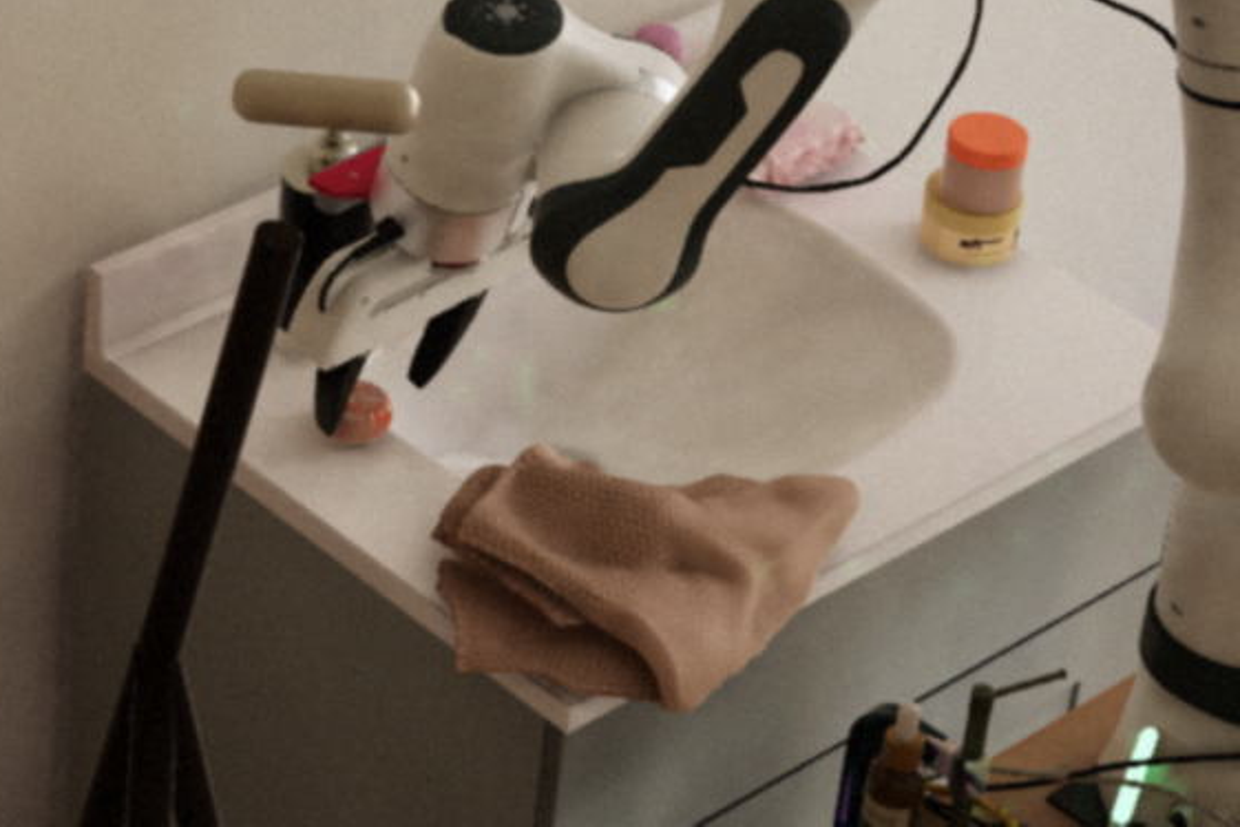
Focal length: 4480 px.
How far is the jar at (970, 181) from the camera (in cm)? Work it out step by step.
Physical size ~ 5.5 cm
Edge pixels: (942, 177), (1020, 190)
Apparent size = sqrt((1020 - 942)**2 + (190 - 177)**2) = 79 px
Depth = focal length * physical size / apparent size = 4480 * 5.5 / 79 = 311.9 cm
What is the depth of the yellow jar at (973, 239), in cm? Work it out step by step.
Physical size ~ 6.8 cm
Edge pixels: (917, 230), (1014, 247)
Apparent size = sqrt((1014 - 917)**2 + (247 - 230)**2) = 98 px
Depth = focal length * physical size / apparent size = 4480 * 6.8 / 98 = 310.9 cm
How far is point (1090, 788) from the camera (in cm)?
273.6
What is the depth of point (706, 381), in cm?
316.7
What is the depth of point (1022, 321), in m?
3.076
